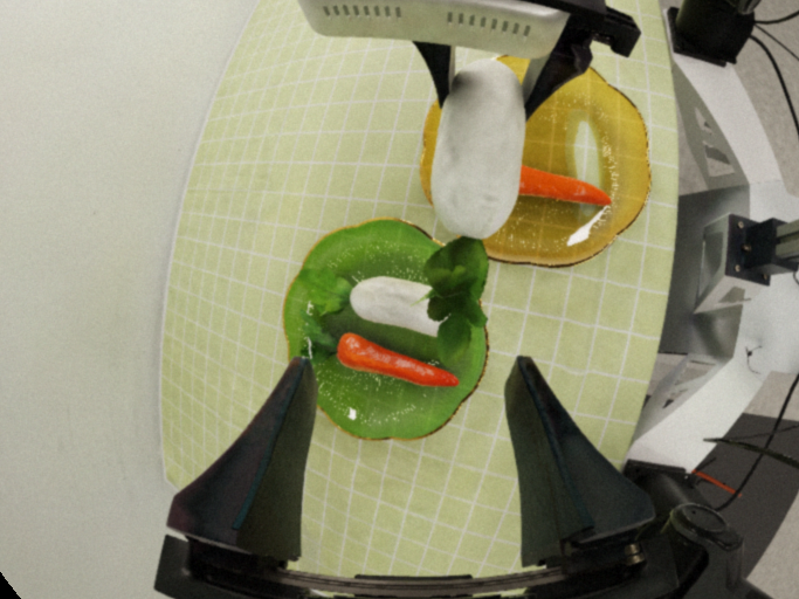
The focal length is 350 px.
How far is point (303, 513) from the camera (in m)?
0.434
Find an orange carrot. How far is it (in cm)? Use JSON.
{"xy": [410, 367], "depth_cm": 36.6}
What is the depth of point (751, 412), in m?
0.743
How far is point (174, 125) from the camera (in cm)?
51.9
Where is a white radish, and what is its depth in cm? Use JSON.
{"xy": [463, 158], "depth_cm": 18.0}
